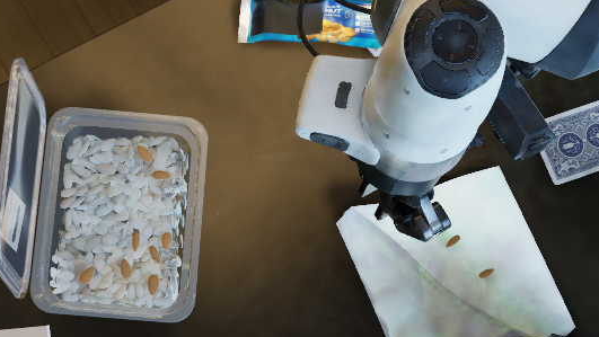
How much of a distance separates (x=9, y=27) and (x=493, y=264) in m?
1.029

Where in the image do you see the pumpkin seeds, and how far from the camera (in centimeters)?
(105, 198), 165.9 centimeters

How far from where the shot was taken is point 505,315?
1689mm

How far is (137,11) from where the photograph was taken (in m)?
2.558

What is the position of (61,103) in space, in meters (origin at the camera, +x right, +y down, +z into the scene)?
(-0.215, -0.059, 1.731)

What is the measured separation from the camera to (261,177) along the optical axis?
1725mm

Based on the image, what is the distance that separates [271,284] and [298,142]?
136 millimetres

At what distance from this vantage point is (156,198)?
1.658 meters

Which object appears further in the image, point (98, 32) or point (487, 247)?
point (98, 32)

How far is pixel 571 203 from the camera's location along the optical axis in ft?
5.719

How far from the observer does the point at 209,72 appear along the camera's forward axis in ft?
5.750

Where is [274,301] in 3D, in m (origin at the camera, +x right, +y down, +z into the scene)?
(-0.022, 0.118, 1.690)

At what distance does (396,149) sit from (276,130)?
361 mm

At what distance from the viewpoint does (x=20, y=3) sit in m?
2.546

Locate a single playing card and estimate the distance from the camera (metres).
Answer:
(586,141), 1.762 metres

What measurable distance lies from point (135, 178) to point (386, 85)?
396 millimetres

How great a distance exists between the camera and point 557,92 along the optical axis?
1.777 meters

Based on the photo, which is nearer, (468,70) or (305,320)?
(468,70)

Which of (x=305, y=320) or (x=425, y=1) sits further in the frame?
(x=305, y=320)
